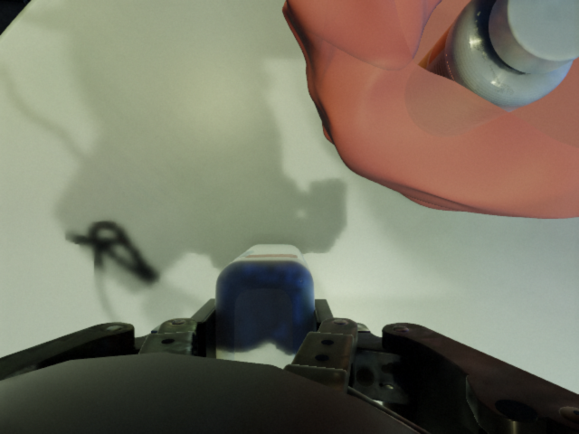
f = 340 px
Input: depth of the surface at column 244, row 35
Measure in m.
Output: 0.227
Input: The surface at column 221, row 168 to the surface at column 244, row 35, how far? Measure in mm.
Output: 91
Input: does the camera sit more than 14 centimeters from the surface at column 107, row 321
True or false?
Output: true
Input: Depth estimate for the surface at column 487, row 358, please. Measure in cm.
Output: 8.2
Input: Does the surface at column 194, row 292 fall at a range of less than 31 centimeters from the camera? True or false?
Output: true
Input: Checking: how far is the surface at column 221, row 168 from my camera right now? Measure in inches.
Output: 8.9
